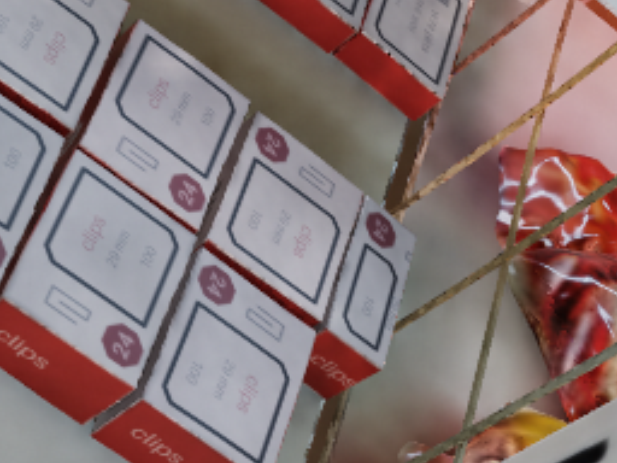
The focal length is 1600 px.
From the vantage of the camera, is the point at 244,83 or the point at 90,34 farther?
the point at 244,83

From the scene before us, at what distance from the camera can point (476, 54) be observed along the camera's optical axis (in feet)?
1.784

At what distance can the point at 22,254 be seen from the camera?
14.45 inches

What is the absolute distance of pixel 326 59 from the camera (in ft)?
1.676

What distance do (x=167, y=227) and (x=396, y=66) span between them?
0.136 m

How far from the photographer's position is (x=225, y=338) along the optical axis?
39.5 centimetres

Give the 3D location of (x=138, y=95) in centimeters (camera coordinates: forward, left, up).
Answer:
(41.5, 4.4, 3.5)

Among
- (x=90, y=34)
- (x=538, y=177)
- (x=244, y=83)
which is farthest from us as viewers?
(x=538, y=177)

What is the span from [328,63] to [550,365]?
0.133 meters

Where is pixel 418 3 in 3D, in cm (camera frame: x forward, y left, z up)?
(52.9, -3.5, 7.3)

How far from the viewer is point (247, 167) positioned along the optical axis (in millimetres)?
428

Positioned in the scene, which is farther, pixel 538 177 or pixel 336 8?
pixel 538 177

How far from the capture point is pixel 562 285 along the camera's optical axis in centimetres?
56.2

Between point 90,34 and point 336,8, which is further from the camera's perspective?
point 336,8

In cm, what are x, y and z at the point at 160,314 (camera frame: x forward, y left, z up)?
(38.5, 3.6, -2.0)

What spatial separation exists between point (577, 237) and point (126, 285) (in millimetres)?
246

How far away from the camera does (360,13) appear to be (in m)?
0.507

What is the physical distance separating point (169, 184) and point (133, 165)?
0.43 inches

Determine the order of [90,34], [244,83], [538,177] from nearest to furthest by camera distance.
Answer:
[90,34] → [244,83] → [538,177]

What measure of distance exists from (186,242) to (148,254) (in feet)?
0.045

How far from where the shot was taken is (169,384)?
1.238 ft

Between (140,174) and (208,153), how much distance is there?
25 mm

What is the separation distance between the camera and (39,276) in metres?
0.367
